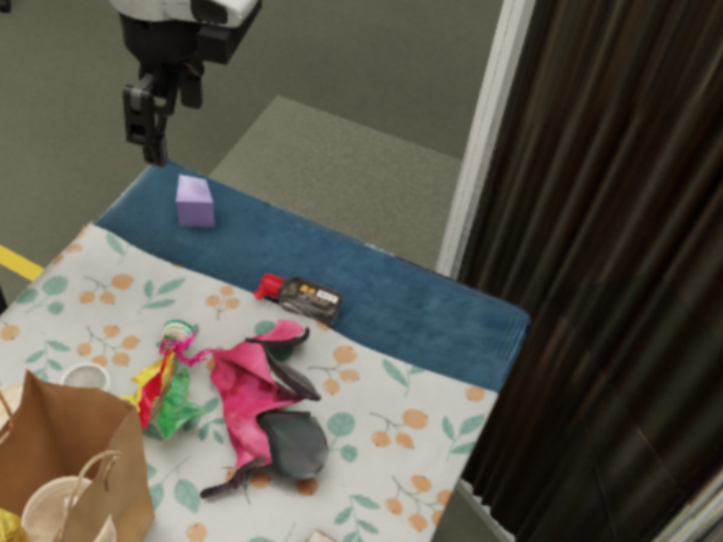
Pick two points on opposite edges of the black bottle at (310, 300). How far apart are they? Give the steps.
Physical span ≈ 8.3 cm
Endpoints: (279, 289), (339, 310)
Span in the image = √((339 - 279)² + (310 - 289)²) = 64 px
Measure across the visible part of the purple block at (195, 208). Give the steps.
Physical span ≈ 6.9 cm
Endpoints: (195, 177), (195, 226)
Span in the image = 226 - 177 = 49 px
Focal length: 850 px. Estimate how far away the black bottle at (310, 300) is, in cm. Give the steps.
Distance = focal length · physical span / span in the image = 850 · 8.3 / 64 = 110.2 cm
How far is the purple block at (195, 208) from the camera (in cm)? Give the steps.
Distance = focal length · physical span / span in the image = 850 · 6.9 / 49 = 119.7 cm
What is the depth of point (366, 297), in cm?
113.7
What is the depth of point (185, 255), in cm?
118.3
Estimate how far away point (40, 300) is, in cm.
112.6
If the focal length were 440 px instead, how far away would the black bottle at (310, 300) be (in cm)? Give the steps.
Distance = focal length · physical span / span in the image = 440 · 8.3 / 64 = 57.1 cm
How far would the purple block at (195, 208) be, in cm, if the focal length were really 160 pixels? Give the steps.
Distance = focal length · physical span / span in the image = 160 · 6.9 / 49 = 22.5 cm
